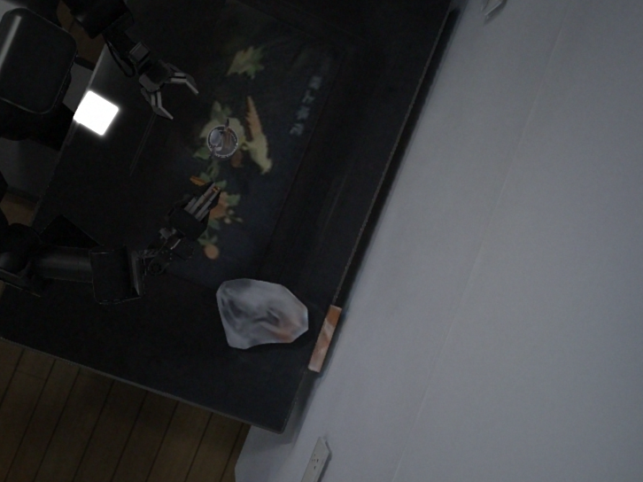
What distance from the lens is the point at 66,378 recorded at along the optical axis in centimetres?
231.2

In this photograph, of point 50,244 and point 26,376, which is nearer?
point 50,244

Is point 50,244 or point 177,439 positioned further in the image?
point 177,439

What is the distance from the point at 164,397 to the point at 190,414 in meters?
0.13

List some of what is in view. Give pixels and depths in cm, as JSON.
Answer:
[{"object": "small wooden block", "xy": [323, 345], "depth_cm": 162.3}, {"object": "plastic bag", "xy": [243, 313], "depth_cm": 157.5}]

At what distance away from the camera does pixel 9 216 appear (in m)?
2.27

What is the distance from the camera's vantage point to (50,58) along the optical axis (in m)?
0.94

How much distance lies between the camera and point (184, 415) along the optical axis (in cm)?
239.5

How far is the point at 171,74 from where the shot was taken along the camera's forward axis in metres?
1.42

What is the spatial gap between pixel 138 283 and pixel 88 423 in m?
1.40

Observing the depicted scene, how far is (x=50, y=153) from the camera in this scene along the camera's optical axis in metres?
2.10

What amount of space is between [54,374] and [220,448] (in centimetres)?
74.6

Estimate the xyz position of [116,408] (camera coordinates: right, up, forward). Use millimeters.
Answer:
(-850, -694, 2346)

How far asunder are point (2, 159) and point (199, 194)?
122.1 cm

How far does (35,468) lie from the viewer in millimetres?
2291

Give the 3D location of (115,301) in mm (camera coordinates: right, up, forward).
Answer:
(-442, -130, 1217)

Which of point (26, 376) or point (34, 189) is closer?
point (34, 189)

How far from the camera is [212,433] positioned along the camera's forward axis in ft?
7.92
